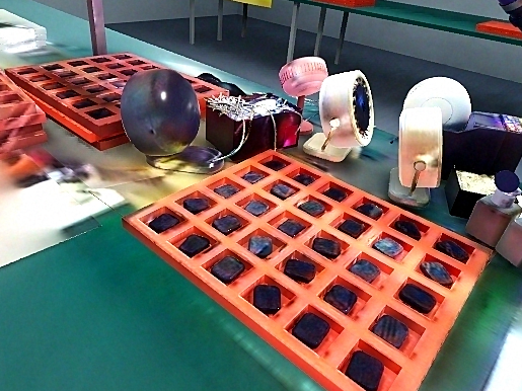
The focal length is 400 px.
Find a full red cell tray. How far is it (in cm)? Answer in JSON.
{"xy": [360, 320], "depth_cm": 46.7}
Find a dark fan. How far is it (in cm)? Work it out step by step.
Pixel: (158, 115)
Opposite edges: (142, 71), (186, 172)
Size in the image = √((186 - 142)² + (172 - 71)²) = 110 px
Actual size ≈ 19.9 cm
Depth = focal length × actual size / size in the image = 400 × 19.9 / 110 = 72.4 cm
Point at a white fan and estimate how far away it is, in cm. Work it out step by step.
Pixel: (402, 189)
Opposite edges: (412, 205), (421, 107)
Size in the image = √((421 - 412)² + (205 - 107)²) = 98 px
Actual size ≈ 17.6 cm
Depth = focal length × actual size / size in the image = 400 × 17.6 / 98 = 71.8 cm
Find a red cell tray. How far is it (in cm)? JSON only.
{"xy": [105, 125], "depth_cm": 77.3}
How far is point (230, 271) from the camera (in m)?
0.522
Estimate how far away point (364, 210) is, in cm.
67.4
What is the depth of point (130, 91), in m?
0.692
